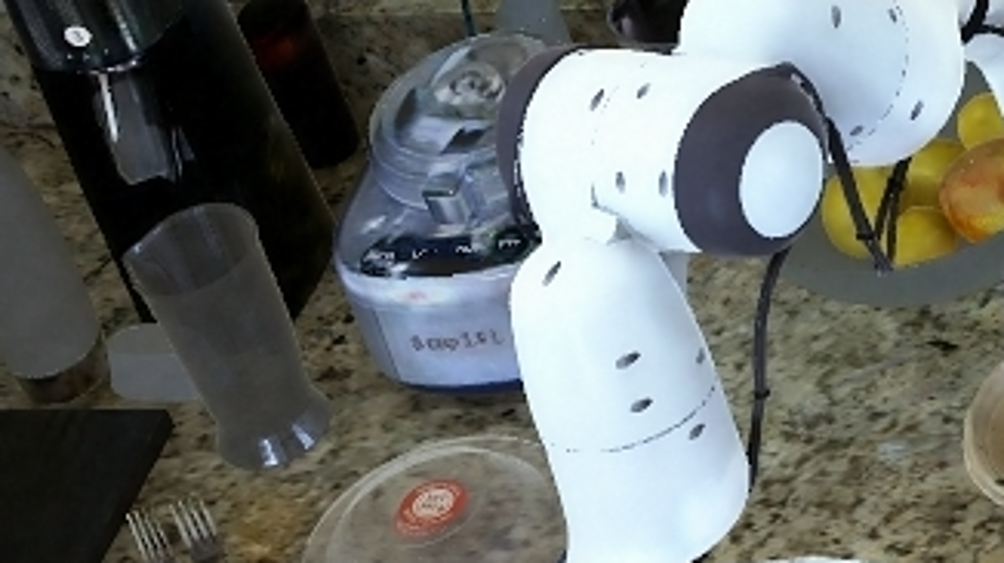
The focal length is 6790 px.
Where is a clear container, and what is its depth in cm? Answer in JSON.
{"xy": [235, 284], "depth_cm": 488.8}
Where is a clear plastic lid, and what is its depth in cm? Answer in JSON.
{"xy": [500, 512], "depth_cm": 481.3}
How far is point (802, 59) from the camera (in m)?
3.96
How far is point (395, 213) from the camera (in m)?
4.96
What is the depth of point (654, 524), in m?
3.95
